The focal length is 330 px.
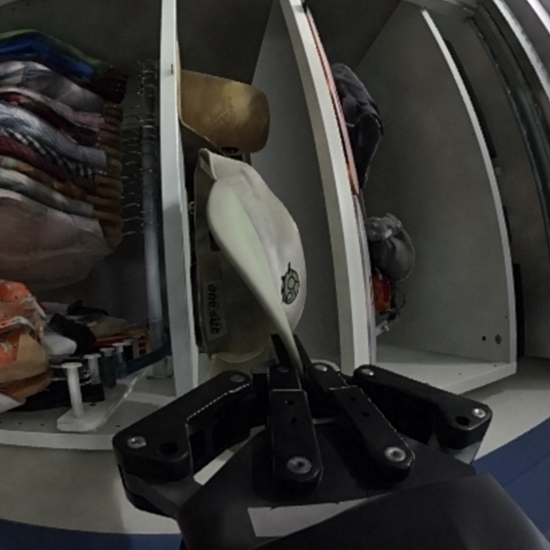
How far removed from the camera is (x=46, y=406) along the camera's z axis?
31.0 centimetres

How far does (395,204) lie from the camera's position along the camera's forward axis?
69.6cm

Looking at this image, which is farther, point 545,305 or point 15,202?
point 545,305

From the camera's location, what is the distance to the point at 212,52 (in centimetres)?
63.9

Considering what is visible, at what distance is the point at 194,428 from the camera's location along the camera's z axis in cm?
9.4

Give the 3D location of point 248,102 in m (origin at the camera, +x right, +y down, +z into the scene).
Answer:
(-0.037, -0.294, 0.509)

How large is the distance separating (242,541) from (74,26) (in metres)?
0.781

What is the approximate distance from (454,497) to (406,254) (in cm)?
55.0

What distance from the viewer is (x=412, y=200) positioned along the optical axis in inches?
24.91

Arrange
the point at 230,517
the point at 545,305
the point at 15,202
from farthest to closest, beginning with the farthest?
1. the point at 545,305
2. the point at 15,202
3. the point at 230,517

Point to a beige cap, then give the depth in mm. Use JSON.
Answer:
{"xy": [241, 304], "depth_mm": 350}

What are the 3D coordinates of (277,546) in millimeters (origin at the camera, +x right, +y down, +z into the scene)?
(2, 39, 36)

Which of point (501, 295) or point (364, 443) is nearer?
point (364, 443)

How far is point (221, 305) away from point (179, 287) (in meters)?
0.047

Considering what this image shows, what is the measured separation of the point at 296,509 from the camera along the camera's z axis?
6.1cm

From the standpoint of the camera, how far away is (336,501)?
0.064 meters

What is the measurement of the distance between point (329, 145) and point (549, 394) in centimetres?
46.9

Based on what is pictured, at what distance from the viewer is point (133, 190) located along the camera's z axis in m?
0.881
